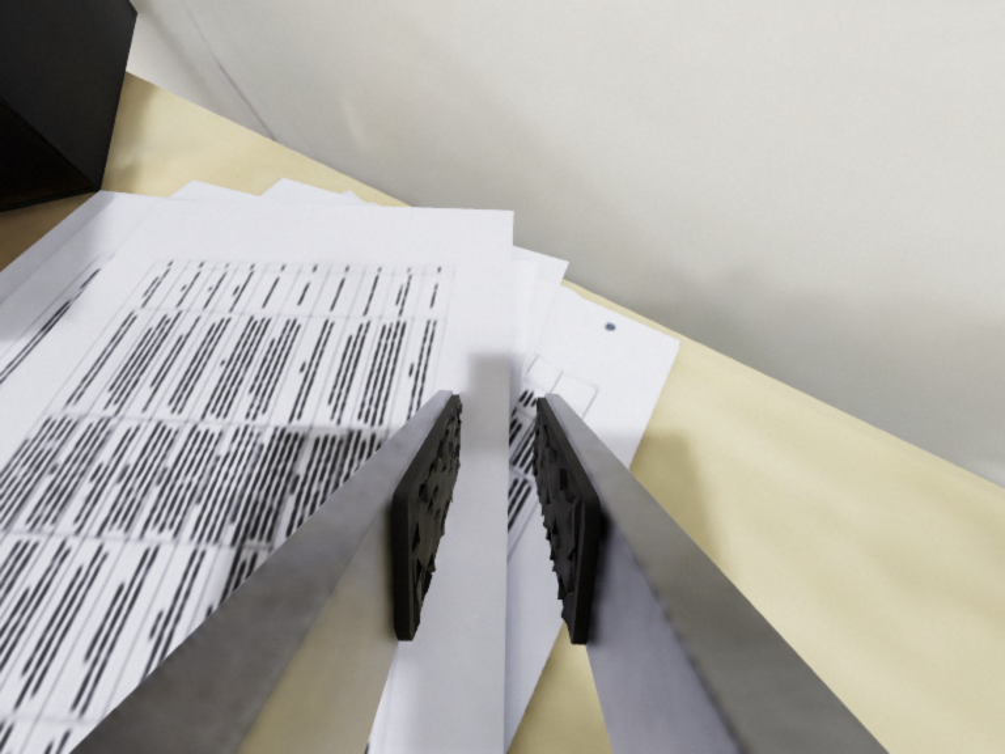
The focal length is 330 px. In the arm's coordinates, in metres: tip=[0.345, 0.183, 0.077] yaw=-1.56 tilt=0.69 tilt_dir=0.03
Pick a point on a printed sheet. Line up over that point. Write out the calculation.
Printed sheet: at (45, 310)
Where the gripper would land: (498, 464)
Gap right in the picture ≈ -0.228 m
Gap up in the picture ≈ 0.072 m
Picture right, in the arm's axes = (cos(yaw), sin(yaw)) = (cos(-1.56), sin(-1.56)) = (0.011, -1.000)
Picture up, in the arm's axes = (-sin(yaw), cos(yaw)) = (1.000, 0.011)
Move = gap right × picture right + gap up × picture up = -0.228 × (0.011, -1.000) + 0.072 × (1.000, 0.011) = (0.069, 0.229) m
New position = tip + move = (0.345, 0.183) + (0.069, 0.229) = (0.414, 0.412) m
Length of the move = √(0.069² + 0.229²) = 0.239 m
Lined up to begin with (within 0.02 m)? 0.239 ≥ 0.02, so no
